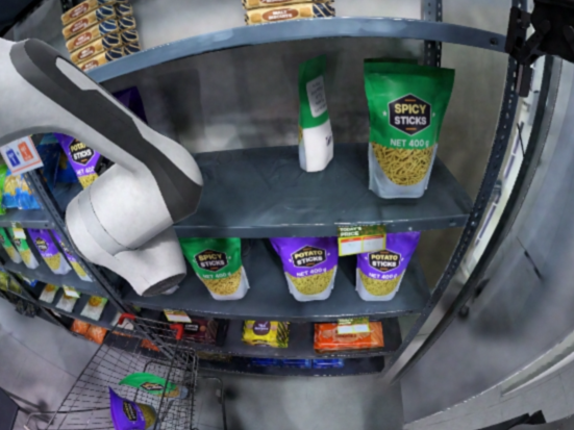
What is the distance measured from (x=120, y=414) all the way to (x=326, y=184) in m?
1.060

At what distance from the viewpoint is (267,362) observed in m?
1.270

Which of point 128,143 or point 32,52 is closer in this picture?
point 32,52

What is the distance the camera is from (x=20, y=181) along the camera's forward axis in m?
0.665

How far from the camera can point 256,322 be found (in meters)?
1.054

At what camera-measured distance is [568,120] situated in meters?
0.262

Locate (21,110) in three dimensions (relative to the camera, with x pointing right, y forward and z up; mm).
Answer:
(-169, 97, 63)

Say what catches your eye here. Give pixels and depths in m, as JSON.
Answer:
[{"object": "green snack packet", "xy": [408, 153], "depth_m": 0.481}, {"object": "cream biscuit packet", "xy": [102, 27], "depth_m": 0.446}]

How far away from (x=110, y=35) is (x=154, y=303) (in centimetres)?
86.9

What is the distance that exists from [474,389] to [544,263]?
1.535 feet

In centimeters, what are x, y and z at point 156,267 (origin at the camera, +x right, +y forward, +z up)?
(-15.8, 29.1, -6.5)

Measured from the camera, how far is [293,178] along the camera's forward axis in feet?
2.174

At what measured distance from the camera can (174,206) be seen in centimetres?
24.7

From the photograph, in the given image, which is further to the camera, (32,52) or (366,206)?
(366,206)

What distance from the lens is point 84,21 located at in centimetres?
41.9

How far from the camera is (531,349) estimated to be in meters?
0.354

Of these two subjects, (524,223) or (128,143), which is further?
(524,223)

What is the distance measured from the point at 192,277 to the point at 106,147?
0.830 m
